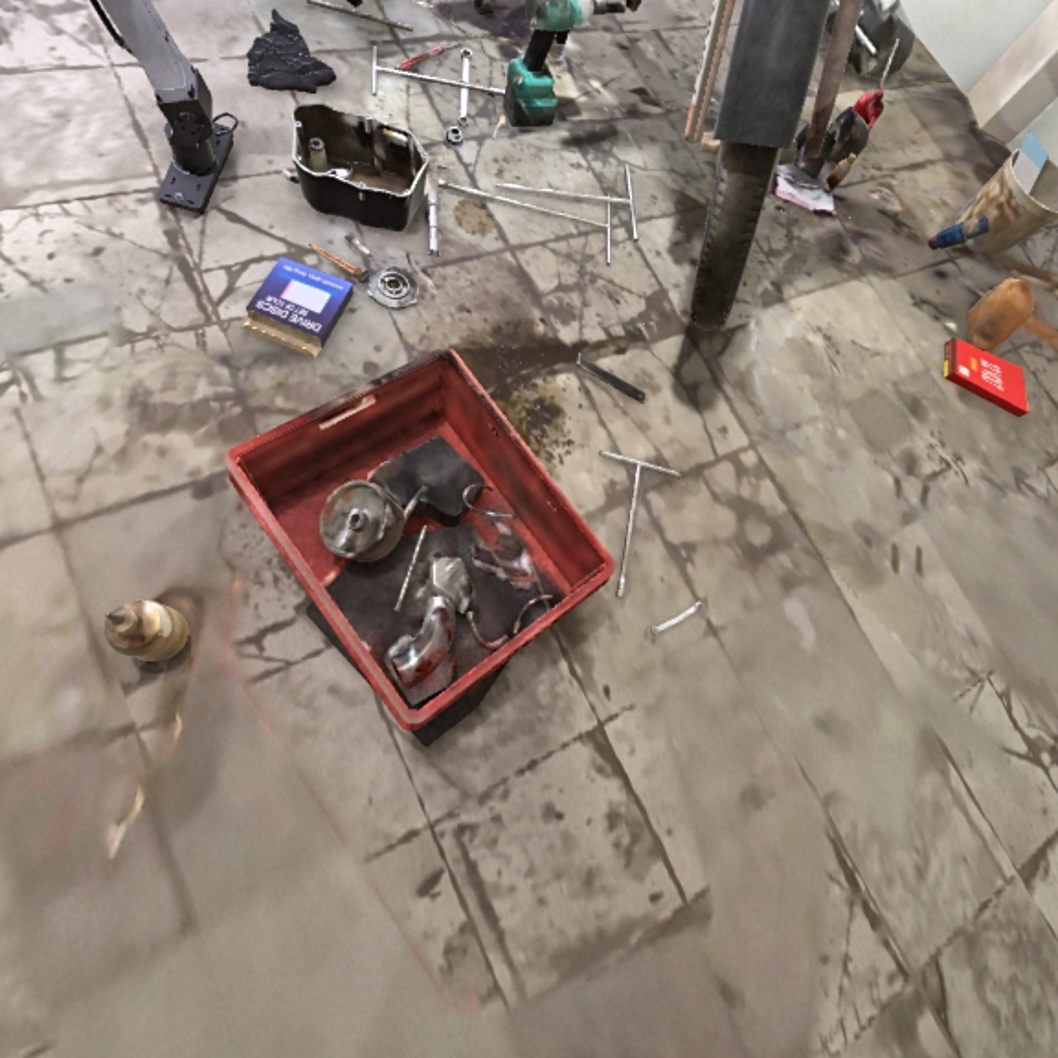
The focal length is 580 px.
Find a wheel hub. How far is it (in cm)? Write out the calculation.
Location: (371, 529)
Opposite edges: (323, 508), (400, 534)
Apparent size = sqrt((400 - 323)**2 + (534 - 508)**2) = 81 px
Physical size ~ 12.2 cm
Distance = focal length * physical size / apparent size = 580 * 12.2 / 81 = 87.4 cm
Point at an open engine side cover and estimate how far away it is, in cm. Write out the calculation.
Location: (359, 160)
Opposite edges: (341, 216), (367, 113)
Apparent size = sqrt((367 - 341)**2 + (216 - 113)**2) = 106 px
Physical size ~ 18.8 cm
Distance = focal length * physical size / apparent size = 580 * 18.8 / 106 = 102.9 cm
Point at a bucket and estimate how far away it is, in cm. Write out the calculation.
Location: (1012, 204)
Opposite edges: (988, 181), (1037, 231)
Apparent size = sqrt((1037 - 988)**2 + (231 - 181)**2) = 70 px
Physical size ~ 17.8 cm
Distance = focal length * physical size / apparent size = 580 * 17.8 / 70 = 147.5 cm
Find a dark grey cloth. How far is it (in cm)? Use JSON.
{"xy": [272, 65], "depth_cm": 115.4}
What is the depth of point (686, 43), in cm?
154.2
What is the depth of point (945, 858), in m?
1.008
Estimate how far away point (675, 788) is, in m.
0.926
